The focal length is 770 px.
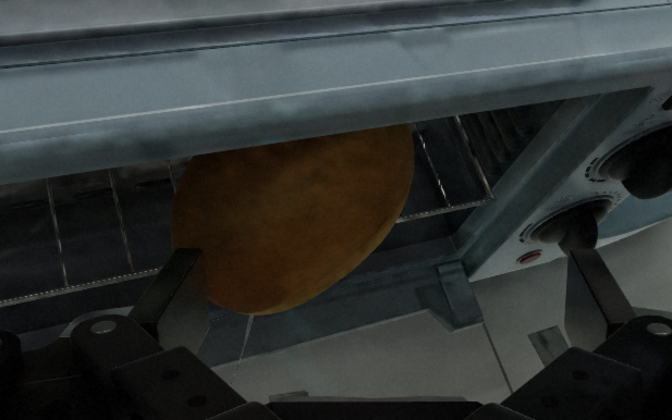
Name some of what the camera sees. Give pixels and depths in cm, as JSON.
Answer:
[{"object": "wire rack", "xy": [2, 301], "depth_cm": 24.4}]

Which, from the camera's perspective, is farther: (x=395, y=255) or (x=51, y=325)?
(x=395, y=255)

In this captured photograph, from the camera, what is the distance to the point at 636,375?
0.379ft

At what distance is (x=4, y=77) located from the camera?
15.5 centimetres

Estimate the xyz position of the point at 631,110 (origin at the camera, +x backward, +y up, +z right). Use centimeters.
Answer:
(-22.8, 3.0, 9.1)

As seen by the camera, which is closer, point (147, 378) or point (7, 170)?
point (147, 378)

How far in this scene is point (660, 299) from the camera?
1.343 feet

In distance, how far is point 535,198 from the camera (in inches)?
11.21

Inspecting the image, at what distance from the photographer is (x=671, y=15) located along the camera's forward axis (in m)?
0.211

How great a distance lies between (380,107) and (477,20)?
0.039 m

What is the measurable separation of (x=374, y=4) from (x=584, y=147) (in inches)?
4.24

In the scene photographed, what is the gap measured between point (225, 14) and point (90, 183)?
0.501 ft

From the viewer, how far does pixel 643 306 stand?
405 millimetres

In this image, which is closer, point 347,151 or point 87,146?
point 87,146

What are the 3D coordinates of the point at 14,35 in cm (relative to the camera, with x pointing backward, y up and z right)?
(-15.3, 3.4, -6.2)

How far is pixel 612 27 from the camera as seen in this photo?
20.3 cm

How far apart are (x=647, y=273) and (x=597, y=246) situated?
1.66 inches

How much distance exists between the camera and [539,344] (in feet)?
1.251
